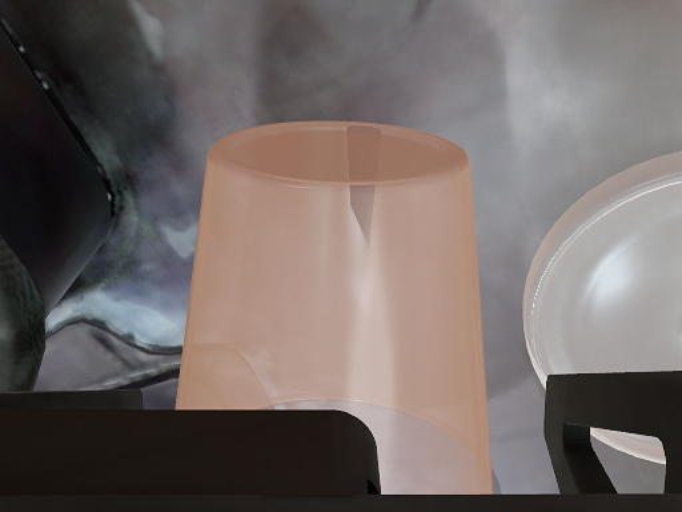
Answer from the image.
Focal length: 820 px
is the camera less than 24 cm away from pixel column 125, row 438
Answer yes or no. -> yes
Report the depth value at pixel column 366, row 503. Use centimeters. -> 8.1
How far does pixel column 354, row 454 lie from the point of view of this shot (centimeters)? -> 9.3
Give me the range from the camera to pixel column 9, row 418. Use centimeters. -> 10.2
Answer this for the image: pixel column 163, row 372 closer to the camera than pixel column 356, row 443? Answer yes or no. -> no
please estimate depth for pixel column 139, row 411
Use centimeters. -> 10.3
